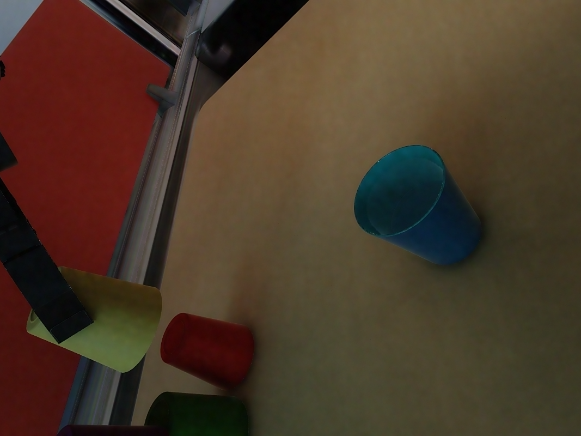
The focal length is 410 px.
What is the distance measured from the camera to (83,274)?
0.33 metres

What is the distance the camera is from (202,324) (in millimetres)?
442

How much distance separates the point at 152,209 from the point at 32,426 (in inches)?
15.79

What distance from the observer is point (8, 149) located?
0.26 meters

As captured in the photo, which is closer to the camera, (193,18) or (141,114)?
(141,114)

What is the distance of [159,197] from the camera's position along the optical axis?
2.756ft

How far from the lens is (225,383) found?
0.45 meters

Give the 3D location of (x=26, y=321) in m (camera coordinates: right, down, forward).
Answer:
(-0.389, 0.153, 0.593)

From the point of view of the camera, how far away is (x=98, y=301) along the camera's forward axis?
0.32 metres

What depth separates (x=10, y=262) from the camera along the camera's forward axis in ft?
0.84

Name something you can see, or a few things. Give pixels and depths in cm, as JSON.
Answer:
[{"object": "blue plastic cup", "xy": [425, 192], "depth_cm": 34.0}, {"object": "red plastic cup", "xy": [200, 342], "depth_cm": 42.9}]

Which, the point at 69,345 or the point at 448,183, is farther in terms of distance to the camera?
the point at 69,345

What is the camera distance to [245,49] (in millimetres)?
1242

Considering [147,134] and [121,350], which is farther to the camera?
[147,134]

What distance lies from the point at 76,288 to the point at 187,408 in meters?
0.16

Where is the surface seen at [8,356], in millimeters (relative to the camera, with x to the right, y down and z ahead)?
(-391, 193, 559)

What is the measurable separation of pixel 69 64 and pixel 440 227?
87.7 centimetres

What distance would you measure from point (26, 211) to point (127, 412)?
362 millimetres
